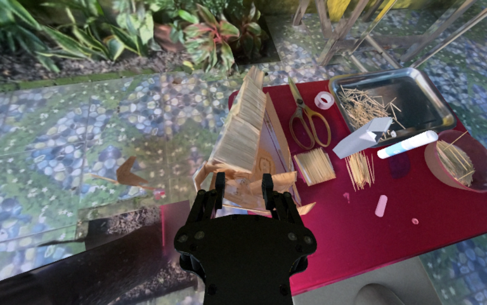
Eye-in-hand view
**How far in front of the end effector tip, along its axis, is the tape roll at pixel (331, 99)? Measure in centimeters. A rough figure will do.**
29 cm

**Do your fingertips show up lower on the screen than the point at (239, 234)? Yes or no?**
no

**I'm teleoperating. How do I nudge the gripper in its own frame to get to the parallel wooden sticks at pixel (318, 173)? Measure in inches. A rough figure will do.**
6 in to the right, then 4 in down, then 6 in forward

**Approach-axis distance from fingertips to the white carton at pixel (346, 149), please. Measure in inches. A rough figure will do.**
7 in

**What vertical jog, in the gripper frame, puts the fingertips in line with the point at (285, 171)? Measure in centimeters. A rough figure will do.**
10 cm down

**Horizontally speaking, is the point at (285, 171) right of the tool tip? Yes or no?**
yes

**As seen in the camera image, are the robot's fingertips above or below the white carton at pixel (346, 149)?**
below

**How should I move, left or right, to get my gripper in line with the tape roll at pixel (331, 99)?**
right

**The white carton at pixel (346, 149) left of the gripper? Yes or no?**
no

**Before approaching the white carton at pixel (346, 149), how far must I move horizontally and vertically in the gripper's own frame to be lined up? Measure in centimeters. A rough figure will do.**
22 cm to the right, then 7 cm down

